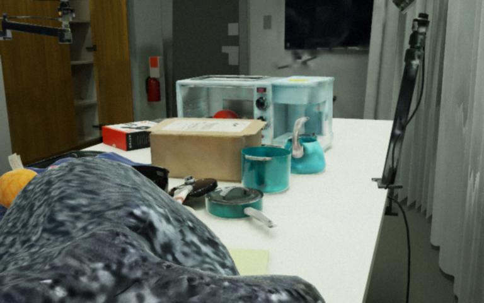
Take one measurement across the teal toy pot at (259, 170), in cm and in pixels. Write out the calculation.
Actual size ≈ 10.6 cm
Opposite edges: (241, 169), (290, 169)
Size in the image = 290 - 241 = 49 px
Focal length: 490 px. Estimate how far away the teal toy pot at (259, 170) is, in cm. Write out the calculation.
Depth = focal length · actual size / size in the image = 490 · 10.6 / 49 = 106.0 cm
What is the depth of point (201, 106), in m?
1.63
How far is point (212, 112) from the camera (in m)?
1.67
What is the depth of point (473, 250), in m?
1.50
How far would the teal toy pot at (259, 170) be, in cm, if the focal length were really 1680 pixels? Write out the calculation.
Depth = focal length · actual size / size in the image = 1680 · 10.6 / 49 = 363.4 cm
